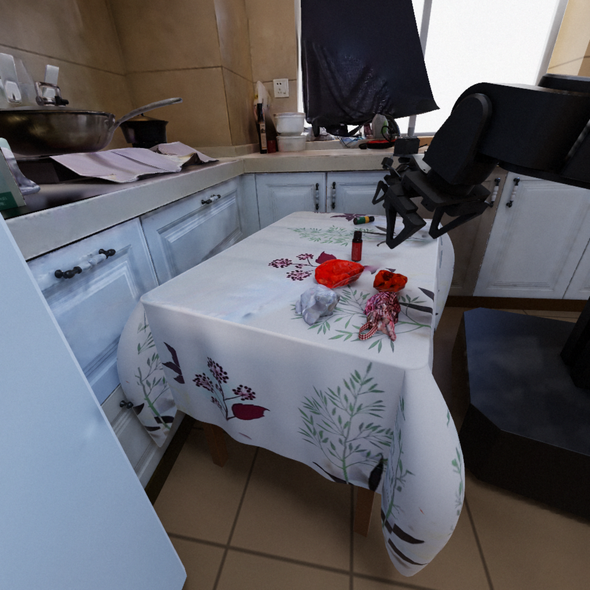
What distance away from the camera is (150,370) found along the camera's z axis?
0.645m

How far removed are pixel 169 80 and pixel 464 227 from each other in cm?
161.0

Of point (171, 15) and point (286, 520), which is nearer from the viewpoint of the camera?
point (286, 520)

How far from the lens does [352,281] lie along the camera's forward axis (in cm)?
61.2

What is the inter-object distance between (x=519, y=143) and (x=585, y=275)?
1.717 meters

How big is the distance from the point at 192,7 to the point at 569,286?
2219mm

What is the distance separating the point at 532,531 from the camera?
2.369ft

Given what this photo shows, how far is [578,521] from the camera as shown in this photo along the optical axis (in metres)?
0.736

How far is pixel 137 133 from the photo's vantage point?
117.7 centimetres

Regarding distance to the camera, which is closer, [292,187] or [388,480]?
[388,480]

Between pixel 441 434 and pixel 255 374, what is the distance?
303 millimetres

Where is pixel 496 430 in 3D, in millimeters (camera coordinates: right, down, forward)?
(490, 329, 709)

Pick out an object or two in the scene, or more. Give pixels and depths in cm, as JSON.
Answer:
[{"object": "crumpled grey plastic bag", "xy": [323, 297], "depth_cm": 48.2}, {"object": "wok", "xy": [46, 132], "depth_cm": 73.6}]

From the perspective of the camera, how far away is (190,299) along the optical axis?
586 millimetres

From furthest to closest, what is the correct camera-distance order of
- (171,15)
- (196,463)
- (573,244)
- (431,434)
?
(573,244) → (171,15) → (196,463) → (431,434)

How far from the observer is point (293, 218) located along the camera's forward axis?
1120 mm

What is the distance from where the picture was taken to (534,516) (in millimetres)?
749

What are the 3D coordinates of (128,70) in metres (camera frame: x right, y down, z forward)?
(-0.817, -1.099, 1.430)
